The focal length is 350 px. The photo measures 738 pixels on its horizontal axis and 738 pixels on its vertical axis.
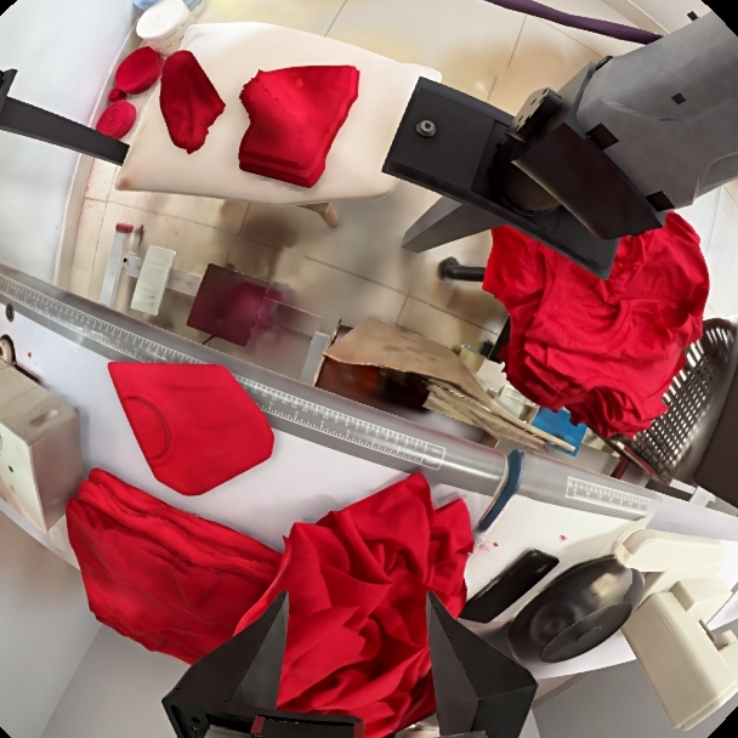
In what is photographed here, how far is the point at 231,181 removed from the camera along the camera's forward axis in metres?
0.495

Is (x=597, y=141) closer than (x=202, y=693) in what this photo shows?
No

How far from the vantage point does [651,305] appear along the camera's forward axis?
0.459 meters

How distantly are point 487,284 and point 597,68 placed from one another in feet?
1.653

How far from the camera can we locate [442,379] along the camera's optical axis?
639mm

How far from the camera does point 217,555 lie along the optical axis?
1.045 feet

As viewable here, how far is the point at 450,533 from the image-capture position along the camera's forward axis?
305 mm

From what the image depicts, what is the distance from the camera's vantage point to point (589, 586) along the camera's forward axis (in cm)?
34.2

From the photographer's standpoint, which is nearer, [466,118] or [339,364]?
[466,118]

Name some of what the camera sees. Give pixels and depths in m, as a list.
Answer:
- red fabric (175, 414): 0.307 m
- round black disc (539, 640): 0.351 m

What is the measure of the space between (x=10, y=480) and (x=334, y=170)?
0.619 metres

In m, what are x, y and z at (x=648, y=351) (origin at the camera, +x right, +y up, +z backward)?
(0.471, 0.030, -0.453)

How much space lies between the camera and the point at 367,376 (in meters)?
0.649

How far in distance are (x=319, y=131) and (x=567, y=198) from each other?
428 millimetres

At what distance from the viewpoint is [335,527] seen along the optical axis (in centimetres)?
31.6

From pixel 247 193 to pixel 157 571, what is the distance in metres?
0.567

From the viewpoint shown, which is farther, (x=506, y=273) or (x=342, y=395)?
(x=342, y=395)

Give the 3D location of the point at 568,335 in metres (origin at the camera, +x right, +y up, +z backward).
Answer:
(0.325, 0.055, -0.502)
